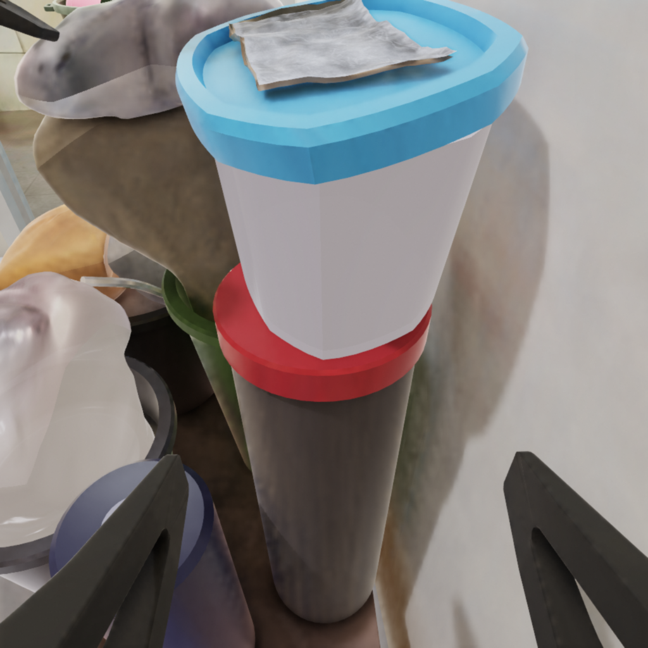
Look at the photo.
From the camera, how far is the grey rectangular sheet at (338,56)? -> 13.6 centimeters.
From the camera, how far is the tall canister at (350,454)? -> 20.7 centimeters.
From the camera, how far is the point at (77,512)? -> 21.9 centimeters.
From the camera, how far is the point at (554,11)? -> 14.2 centimeters.
